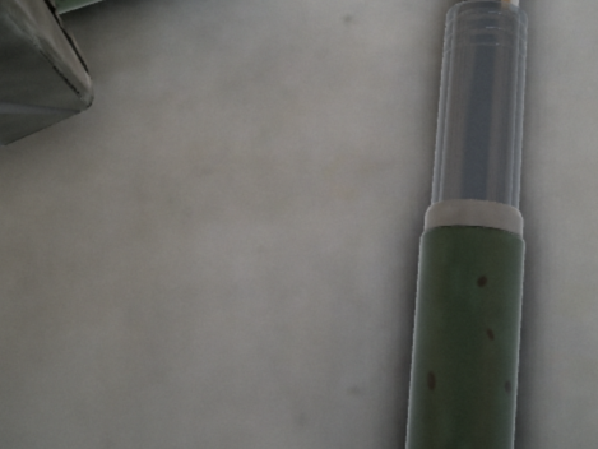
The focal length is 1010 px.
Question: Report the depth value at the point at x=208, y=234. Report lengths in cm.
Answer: 13.3 cm.

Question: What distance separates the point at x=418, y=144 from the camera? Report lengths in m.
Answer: 0.129 m.

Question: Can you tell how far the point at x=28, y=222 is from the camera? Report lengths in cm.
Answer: 13.9 cm.

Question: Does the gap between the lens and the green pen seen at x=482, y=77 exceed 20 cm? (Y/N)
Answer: N.

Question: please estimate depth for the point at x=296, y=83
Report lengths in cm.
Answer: 13.5 cm.

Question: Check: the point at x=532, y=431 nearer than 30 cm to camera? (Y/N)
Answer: Y.

